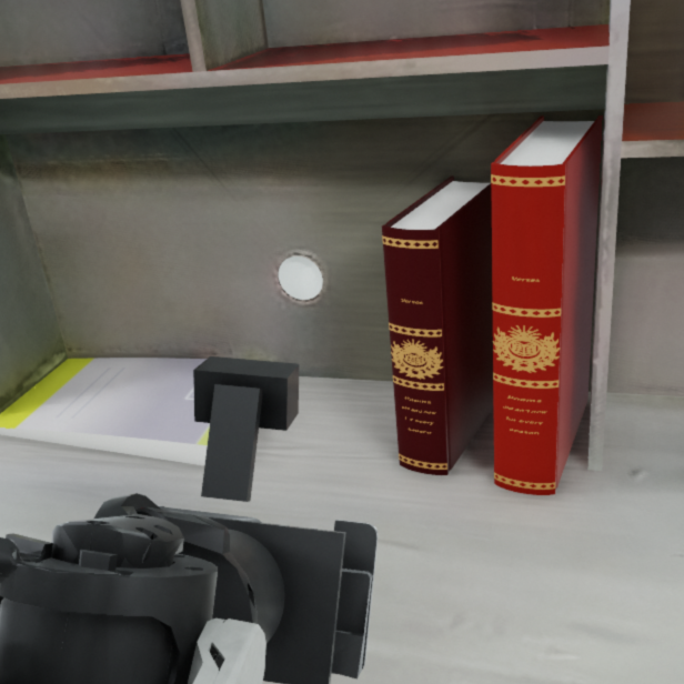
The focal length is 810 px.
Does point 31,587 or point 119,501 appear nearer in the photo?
point 31,587

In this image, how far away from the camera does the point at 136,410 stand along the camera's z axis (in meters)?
0.84

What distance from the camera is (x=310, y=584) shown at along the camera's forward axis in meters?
0.34

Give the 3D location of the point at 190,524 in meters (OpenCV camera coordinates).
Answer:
(-0.053, 0.064, 0.285)

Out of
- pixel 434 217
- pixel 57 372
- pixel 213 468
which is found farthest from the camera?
pixel 57 372

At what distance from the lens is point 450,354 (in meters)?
0.68

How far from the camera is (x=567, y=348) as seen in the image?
25.69 inches

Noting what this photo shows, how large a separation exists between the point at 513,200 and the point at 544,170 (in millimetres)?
30

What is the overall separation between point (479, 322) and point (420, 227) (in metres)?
0.14

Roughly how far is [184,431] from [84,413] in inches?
5.26

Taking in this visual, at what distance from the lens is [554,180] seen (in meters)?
0.56

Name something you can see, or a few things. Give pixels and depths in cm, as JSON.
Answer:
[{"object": "bright red book", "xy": [536, 283], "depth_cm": 59.5}]

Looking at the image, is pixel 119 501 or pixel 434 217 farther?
pixel 434 217

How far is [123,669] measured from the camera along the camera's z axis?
0.21 m

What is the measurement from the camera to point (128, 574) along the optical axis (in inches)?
8.47

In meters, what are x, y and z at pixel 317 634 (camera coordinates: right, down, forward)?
(-0.011, 0.124, 0.340)

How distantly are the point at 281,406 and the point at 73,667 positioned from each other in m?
0.16

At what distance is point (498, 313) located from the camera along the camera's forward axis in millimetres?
622
